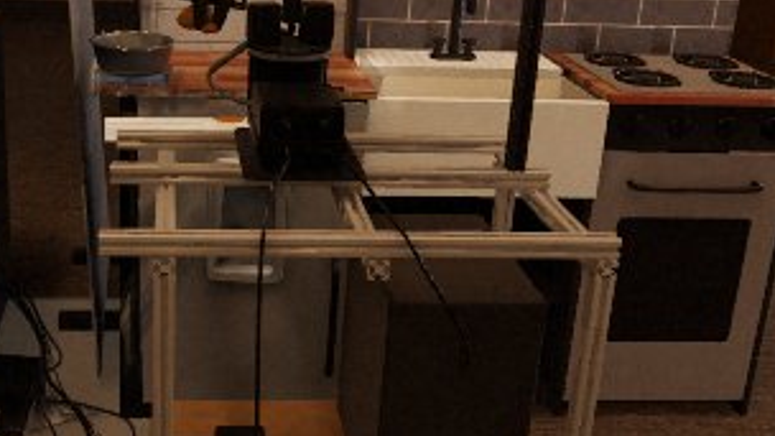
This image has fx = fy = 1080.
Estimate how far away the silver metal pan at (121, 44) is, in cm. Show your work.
Actual span: about 10.5 cm
Edge pixels: (94, 50), (172, 50)
Span in the image = 172 - 94 = 78 px
Distance = focal length * actual span / span in the image = 1080 * 10.5 / 78 = 145.4 cm
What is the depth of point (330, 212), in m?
1.530
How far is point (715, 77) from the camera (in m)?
1.593
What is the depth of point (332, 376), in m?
1.613
